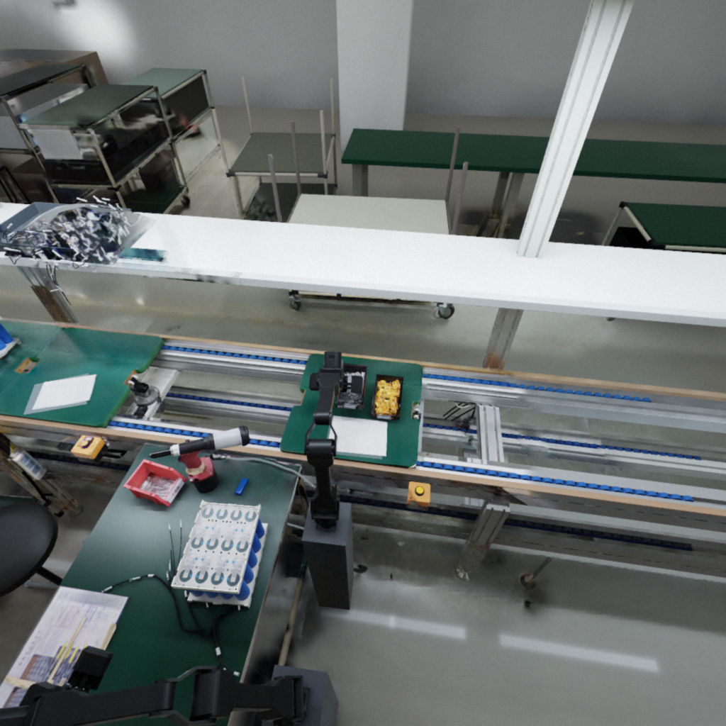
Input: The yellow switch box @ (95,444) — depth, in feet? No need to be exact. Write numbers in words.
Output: five feet
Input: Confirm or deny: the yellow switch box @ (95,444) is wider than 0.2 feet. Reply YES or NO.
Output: YES
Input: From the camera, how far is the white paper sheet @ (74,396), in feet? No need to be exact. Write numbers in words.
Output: five feet
